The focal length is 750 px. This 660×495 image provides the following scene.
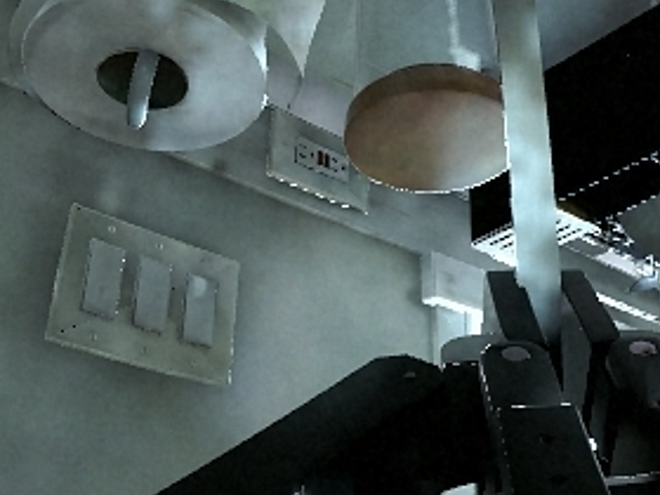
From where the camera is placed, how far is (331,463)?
98 mm

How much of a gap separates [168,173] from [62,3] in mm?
430

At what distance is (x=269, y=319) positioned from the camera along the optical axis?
2.342 feet

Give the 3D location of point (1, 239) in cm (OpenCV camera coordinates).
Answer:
(-26.6, -0.1, 57.0)

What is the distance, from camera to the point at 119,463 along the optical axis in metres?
0.57

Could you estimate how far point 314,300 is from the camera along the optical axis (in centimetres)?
75.6

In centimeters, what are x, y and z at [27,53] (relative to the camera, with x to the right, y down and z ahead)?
(-13.1, -7.9, 29.6)

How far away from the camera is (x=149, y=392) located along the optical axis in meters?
0.61

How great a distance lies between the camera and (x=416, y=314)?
2.755 ft

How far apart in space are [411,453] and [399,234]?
744 mm

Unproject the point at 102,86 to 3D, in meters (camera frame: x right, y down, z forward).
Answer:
(-0.101, -0.069, 0.316)

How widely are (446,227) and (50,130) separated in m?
0.49

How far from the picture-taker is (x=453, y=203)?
3.080 feet

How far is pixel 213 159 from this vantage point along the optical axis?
2.376 feet

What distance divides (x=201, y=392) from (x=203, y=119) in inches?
14.28

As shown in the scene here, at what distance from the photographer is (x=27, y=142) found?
611 mm
